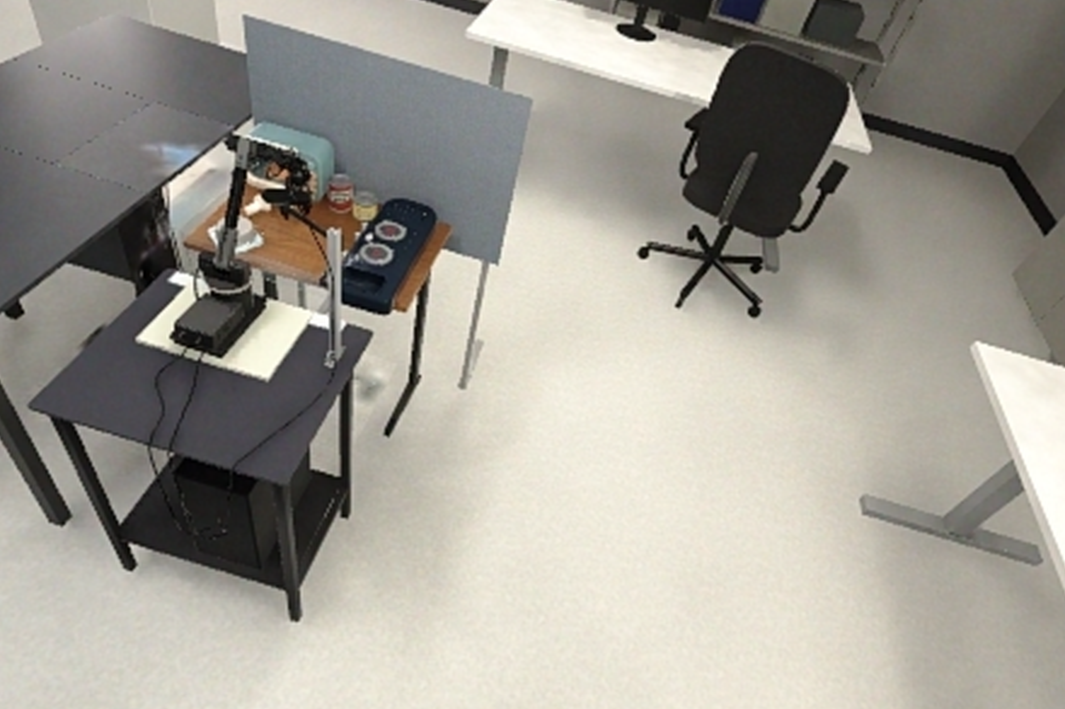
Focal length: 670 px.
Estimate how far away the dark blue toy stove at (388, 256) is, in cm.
183.5
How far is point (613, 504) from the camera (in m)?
2.245
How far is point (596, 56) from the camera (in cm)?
296.0
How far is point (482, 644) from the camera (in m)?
1.843
